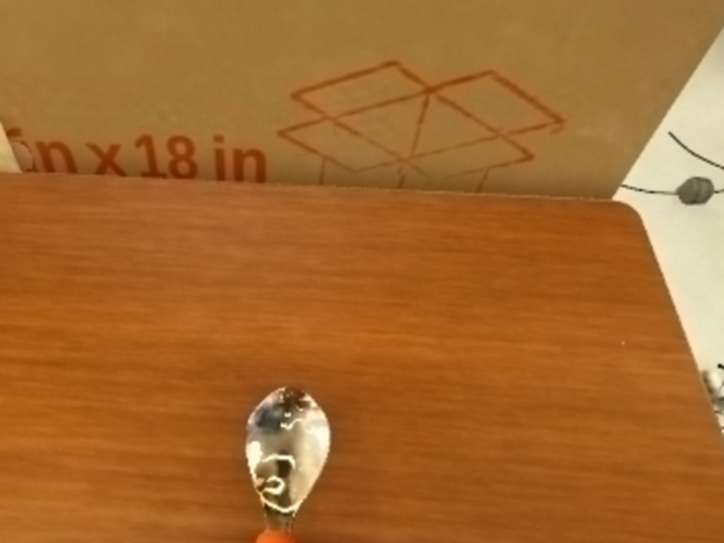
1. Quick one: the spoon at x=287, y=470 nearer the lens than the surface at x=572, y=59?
Yep
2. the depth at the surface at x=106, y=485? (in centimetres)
Around 17.2 centimetres
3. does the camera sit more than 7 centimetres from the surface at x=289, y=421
Yep
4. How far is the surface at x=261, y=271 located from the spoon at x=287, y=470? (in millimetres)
Around 127 millimetres
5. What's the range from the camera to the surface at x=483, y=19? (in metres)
Around 0.261 metres
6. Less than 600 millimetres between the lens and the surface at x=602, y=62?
Yep
